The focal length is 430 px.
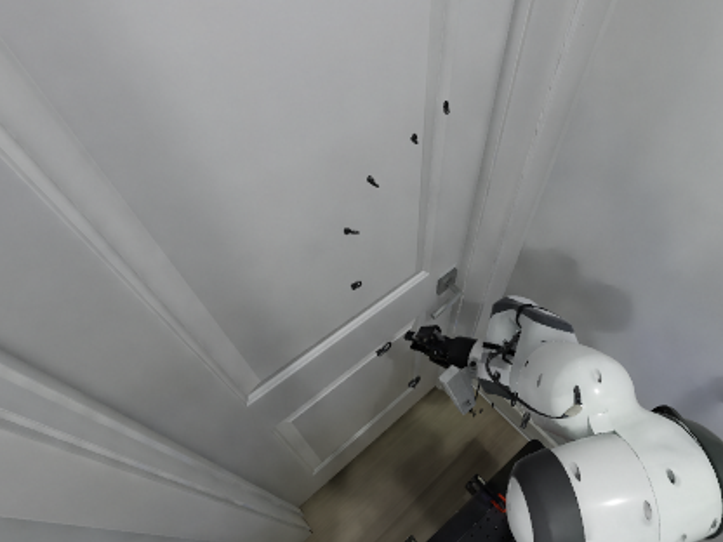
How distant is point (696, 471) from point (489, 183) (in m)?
0.710

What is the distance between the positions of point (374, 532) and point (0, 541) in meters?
1.347

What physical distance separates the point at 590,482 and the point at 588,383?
0.314 ft

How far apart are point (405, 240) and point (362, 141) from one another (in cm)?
29.2

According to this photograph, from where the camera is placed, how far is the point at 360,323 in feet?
3.295

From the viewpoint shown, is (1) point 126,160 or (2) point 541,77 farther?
(2) point 541,77

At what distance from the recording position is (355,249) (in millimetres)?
807

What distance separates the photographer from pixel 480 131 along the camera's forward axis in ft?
2.642

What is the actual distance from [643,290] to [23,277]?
998 mm

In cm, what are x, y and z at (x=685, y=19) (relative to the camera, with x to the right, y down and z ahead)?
(47.7, -36.3, 56.9)

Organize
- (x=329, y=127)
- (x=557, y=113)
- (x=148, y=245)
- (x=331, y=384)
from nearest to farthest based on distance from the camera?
(x=148, y=245), (x=329, y=127), (x=557, y=113), (x=331, y=384)

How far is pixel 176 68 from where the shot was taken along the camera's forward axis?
0.459 m

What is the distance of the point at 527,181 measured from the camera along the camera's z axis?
0.831 metres

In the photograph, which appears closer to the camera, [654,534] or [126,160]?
[654,534]

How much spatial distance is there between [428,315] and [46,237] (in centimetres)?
92.3

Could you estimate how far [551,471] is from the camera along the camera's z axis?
1.016 ft

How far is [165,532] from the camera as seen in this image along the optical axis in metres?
0.782

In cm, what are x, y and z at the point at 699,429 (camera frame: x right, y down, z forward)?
(30.9, 14.5, 30.9)

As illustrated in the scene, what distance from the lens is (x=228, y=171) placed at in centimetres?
55.5

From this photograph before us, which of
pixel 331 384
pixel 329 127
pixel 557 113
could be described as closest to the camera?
pixel 329 127

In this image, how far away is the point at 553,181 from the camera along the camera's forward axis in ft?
3.032

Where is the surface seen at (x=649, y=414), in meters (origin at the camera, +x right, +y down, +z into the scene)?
(0.280, 0.138, 0.342)

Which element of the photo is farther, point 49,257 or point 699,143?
point 699,143
